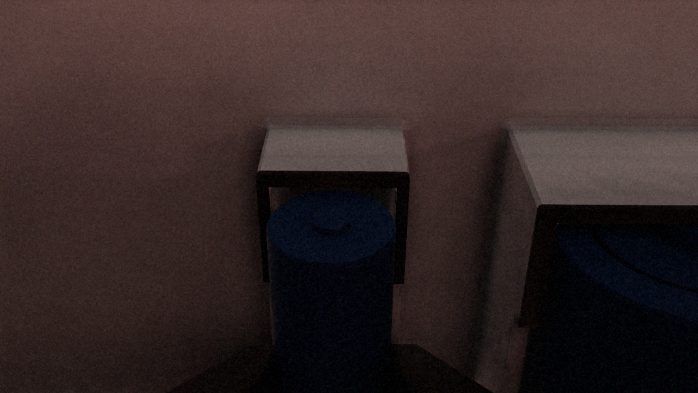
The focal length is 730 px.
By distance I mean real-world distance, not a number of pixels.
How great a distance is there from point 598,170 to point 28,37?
0.072m

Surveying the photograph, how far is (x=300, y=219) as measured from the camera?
0.083 metres

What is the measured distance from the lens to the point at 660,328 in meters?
0.075

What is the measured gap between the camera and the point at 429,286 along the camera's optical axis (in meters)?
0.112

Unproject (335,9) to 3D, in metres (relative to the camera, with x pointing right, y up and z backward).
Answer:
(-0.002, 0.023, -0.089)

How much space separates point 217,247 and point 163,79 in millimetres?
27

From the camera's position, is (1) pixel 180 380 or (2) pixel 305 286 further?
(1) pixel 180 380

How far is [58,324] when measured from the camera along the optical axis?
0.382 feet

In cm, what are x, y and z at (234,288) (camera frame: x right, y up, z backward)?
(-1.8, -1.4, -11.2)

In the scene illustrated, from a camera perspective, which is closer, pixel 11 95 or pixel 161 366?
pixel 11 95

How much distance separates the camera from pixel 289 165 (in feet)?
0.289

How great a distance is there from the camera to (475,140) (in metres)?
0.099

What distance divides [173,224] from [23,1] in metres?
0.036

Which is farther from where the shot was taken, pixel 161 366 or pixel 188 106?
pixel 161 366

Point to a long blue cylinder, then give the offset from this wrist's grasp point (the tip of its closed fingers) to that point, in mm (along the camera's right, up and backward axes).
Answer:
(337, 252), offset (0, 17, 20)

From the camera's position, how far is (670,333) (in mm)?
74

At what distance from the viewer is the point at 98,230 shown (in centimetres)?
10.7
